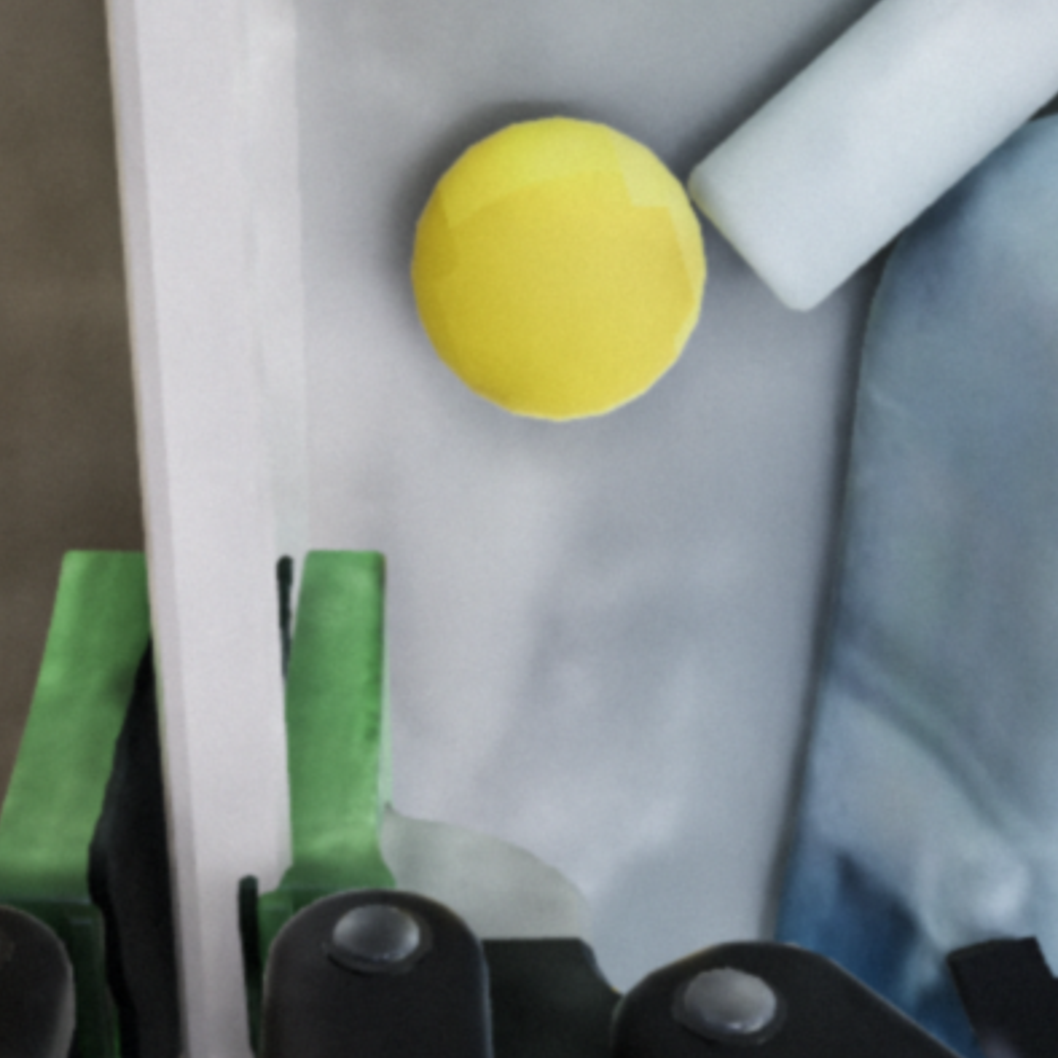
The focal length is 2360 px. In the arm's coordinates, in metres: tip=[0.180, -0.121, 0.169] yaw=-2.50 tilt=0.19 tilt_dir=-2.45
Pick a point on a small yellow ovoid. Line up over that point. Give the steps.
Small yellow ovoid: at (554, 288)
Going straight down, the gripper lands at: (127, 215)
Error right in the image ~ 0.028 m
Error up in the image ~ 0.023 m, after correcting for the viewing angle (in raw pixels, the point is below the landing spot)
Image right, in the arm's axes = (cos(yaw), sin(yaw)) = (cos(-2.50), sin(-2.50)) = (-0.801, -0.598)
Image up, in the arm's axes = (-sin(yaw), cos(yaw)) = (0.598, -0.801)
Move = error right * image right + error up * image up = 0.028 * (-0.801, -0.598) + 0.023 * (0.598, -0.801) = (-0.009, -0.035) m
Target = tip + move = (0.180, -0.121) + (-0.009, -0.035) = (0.171, -0.156) m
Distance to move = sqrt((-0.009)**2 + (-0.035)**2) = 0.036 m
Lined up already (within 0.02 m)? 0.036 >= 0.02, so no
